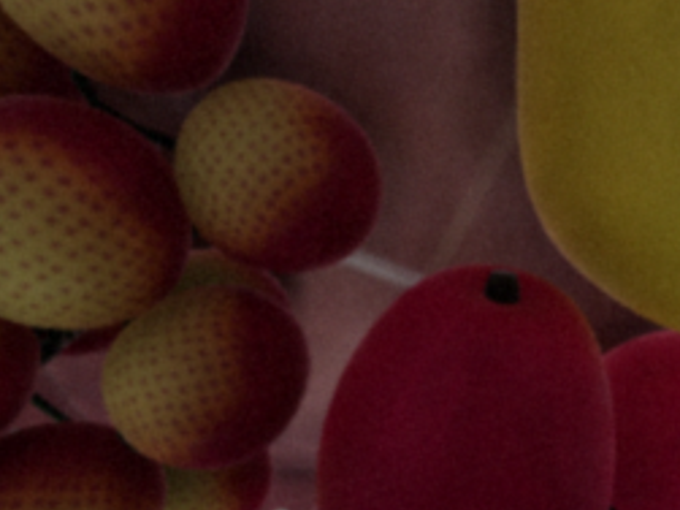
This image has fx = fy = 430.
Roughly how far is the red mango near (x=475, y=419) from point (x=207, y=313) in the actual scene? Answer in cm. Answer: 5.4cm
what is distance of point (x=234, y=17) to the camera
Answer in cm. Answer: 8.3cm
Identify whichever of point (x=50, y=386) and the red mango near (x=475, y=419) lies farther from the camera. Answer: point (x=50, y=386)
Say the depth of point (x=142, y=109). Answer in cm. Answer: 12.0cm
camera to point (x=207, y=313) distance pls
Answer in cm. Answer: 8.2cm
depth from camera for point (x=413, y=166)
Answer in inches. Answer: 4.2in
